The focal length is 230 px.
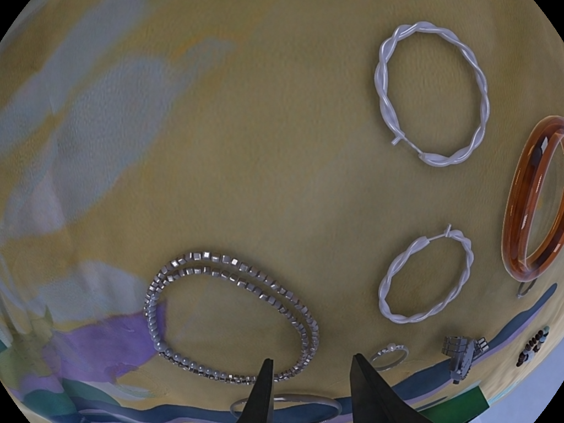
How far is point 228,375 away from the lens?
0.268 ft

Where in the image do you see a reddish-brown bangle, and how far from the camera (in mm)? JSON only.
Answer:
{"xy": [521, 266], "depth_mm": 49}

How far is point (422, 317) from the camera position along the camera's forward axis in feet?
0.220

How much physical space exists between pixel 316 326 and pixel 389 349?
39mm

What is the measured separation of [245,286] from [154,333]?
49 millimetres

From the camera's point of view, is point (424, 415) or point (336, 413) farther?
point (424, 415)

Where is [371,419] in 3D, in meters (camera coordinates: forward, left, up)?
(0.042, -0.026, -0.060)

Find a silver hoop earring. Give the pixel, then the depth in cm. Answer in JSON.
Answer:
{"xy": [379, 80], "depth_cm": 4.1}

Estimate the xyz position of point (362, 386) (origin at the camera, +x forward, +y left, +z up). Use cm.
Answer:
(5.3, -2.5, -5.5)

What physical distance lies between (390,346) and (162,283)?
8.9 cm

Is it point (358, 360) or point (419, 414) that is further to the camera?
point (358, 360)

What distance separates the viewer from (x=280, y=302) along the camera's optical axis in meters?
0.064

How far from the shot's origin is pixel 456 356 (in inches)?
2.44

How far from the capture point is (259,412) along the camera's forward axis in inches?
1.61

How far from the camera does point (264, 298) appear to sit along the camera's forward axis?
6.2cm

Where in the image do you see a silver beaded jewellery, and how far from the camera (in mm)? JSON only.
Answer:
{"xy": [162, 345], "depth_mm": 73}

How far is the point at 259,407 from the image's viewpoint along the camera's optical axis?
0.043 metres

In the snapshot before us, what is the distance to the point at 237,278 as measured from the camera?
60mm

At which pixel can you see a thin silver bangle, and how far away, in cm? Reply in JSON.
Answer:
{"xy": [284, 399], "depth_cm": 8.7}

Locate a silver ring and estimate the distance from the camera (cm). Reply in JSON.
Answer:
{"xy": [400, 347], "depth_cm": 7.5}

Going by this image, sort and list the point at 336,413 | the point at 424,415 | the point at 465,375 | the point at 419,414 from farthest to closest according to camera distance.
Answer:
the point at 424,415, the point at 336,413, the point at 465,375, the point at 419,414
